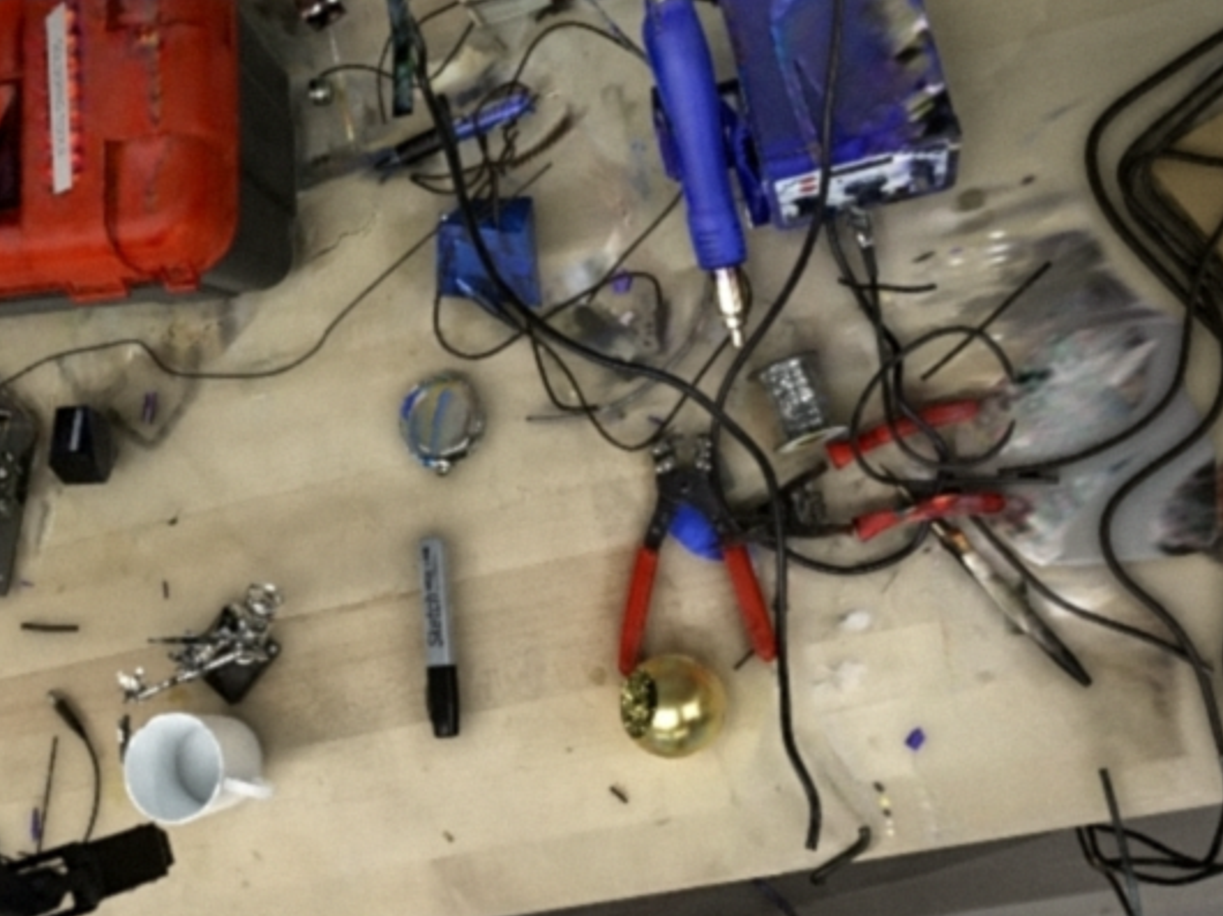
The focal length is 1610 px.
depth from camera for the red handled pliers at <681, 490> Maybe 1108 millimeters.
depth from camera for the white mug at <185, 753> Maybe 1168 millimeters.
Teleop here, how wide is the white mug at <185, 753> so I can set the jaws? roughly 101 millimeters
